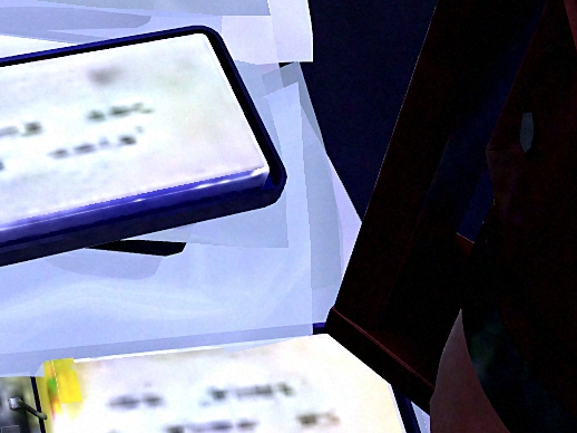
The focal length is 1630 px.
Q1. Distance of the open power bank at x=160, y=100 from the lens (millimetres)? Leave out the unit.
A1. 485

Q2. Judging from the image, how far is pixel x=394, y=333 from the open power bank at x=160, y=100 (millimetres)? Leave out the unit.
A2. 235

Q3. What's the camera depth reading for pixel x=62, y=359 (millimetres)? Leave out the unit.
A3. 461

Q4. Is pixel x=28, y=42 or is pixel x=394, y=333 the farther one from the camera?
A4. pixel x=28, y=42

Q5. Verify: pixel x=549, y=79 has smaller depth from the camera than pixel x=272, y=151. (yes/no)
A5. Yes.

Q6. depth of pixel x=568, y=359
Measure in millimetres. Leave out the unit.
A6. 209

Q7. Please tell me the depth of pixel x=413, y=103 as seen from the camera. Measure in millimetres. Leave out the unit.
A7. 224

